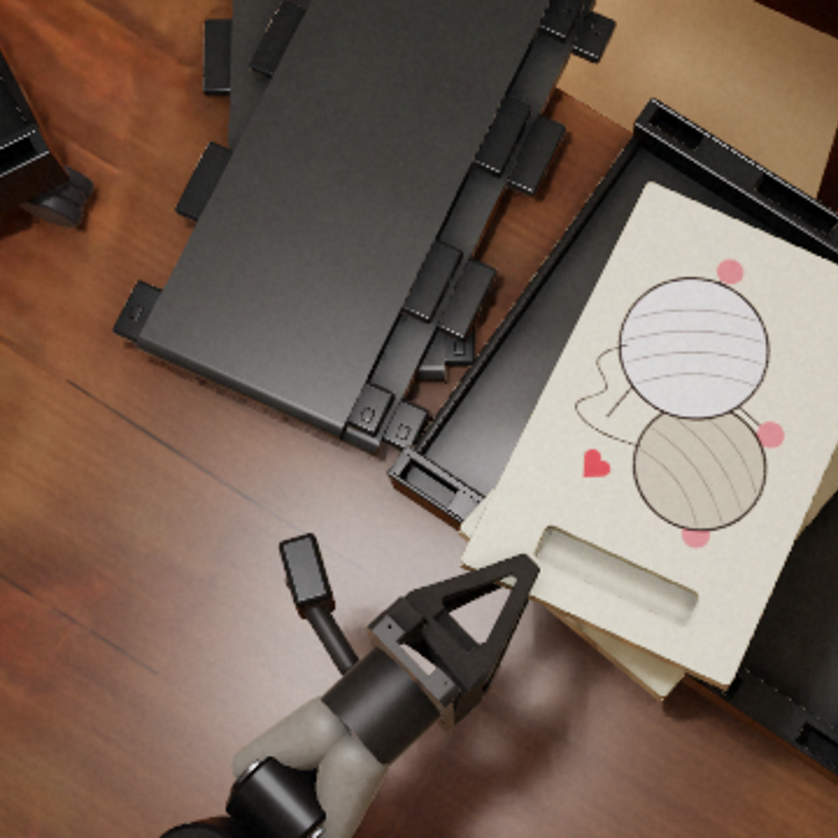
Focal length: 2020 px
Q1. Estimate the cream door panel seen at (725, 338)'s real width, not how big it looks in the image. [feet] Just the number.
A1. 0.6

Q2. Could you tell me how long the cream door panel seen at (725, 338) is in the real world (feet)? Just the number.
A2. 0.9

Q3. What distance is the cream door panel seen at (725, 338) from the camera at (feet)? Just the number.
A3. 4.1

